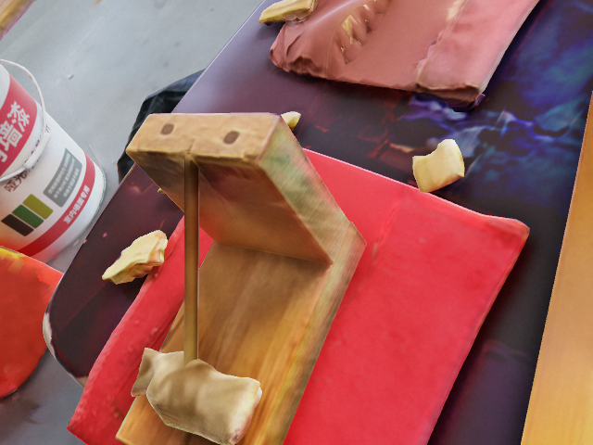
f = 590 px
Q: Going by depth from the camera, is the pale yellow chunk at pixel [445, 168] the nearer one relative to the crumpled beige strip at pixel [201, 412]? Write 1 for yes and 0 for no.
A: 0
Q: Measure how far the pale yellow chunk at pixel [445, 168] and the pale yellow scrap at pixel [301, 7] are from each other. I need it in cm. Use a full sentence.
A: Going straight from the pale yellow chunk at pixel [445, 168] to the pale yellow scrap at pixel [301, 7] covers 16.0 centimetres.
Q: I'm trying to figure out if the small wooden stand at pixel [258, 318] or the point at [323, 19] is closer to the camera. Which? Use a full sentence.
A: Measured from the camera, the closer of the small wooden stand at pixel [258, 318] and the point at [323, 19] is the small wooden stand at pixel [258, 318].
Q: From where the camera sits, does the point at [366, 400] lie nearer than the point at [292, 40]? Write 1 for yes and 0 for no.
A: 1
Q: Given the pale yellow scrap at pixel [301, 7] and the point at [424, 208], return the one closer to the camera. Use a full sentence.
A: Looking at the pale yellow scrap at pixel [301, 7] and the point at [424, 208], the camera sits closer to the point at [424, 208].
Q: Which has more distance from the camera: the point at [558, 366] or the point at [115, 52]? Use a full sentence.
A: Comparing how far the point at [115, 52] and the point at [558, 366] are from the camera, the farther is the point at [115, 52].
